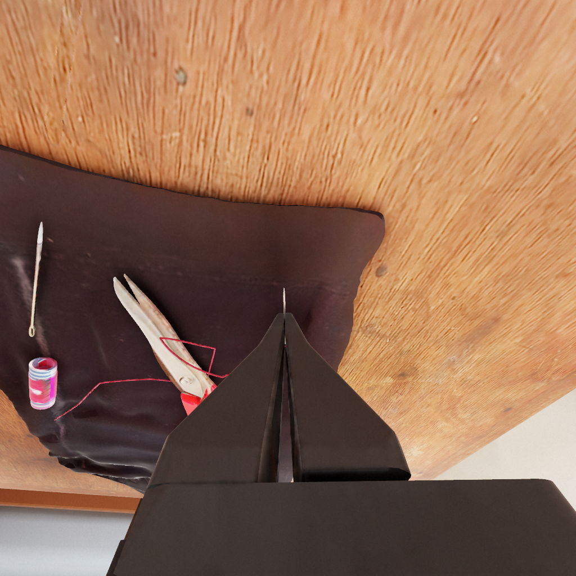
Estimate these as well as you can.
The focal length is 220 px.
Please tell me whether the spot at pixel (61, 249) or the thread spool seen at (41, 387) is farther from the camera.
Out of the spot at pixel (61, 249) and the thread spool seen at (41, 387), the one further from the camera is the thread spool seen at (41, 387).
Is distance camera to the spot at pixel (134, 360) smaller than 30 cm?
yes
How far away from the viewer does the long needle seen at (39, 244) sit?
The long needle seen at (39, 244) appears at a camera distance of 10.4 cm.
ok so the spot at pixel (209, 311) and the spot at pixel (116, 404), which one is further away from the camera in this shot
Between the spot at pixel (209, 311) and the spot at pixel (116, 404), the greater distance from the camera belongs to the spot at pixel (116, 404).
How far into the scene is the spot at pixel (119, 359), counting from the camera?
The spot at pixel (119, 359) has a depth from the camera of 15.0 cm.
Is the spot at pixel (23, 255) nearer the camera than the spot at pixel (311, 369), or is it the reverse?
The nearer to the camera, of the spot at pixel (23, 255) and the spot at pixel (311, 369), is the spot at pixel (311, 369).
how far between the long needle seen at (39, 244) and the thread spool seen at (41, 387)
Measured in 3D, the distance from the long needle seen at (39, 244) to the thread spool seen at (41, 387) is 10.7 cm.
